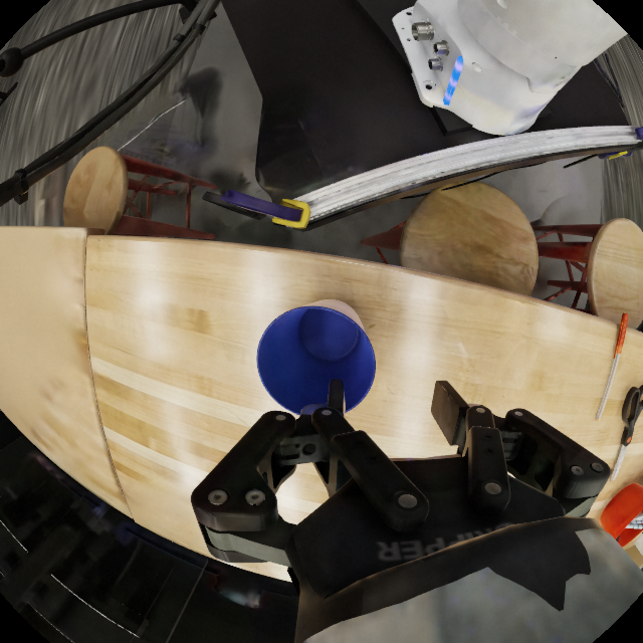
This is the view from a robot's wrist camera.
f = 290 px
how far past the scissors at <630, 423> is the stool at <89, 199>, depth-wise
I need it in mm.
Approx. 396 millimeters
Do you think the point at <197, 538> or the point at <122, 356> is closer to the camera?
The point at <122, 356>
how much farther is the point at <206, 553> compared to the point at <187, 290>
I need it in mm.
Approx. 122 millimeters
Kindly provide the distance between the scissors at <630, 423> and the stool at <89, 199>. I need it in mm.
Approx. 1331 millimeters
From where this photo was taken, how far away is the point at <387, 117>? I need it in mm.
Approx. 259 millimeters
Depth of the point at <388, 39> from the viewer? I need it in mm.
Approx. 221 millimeters
Is the point at <365, 448> less than 70 millimeters from the camera? (Y/N)
N
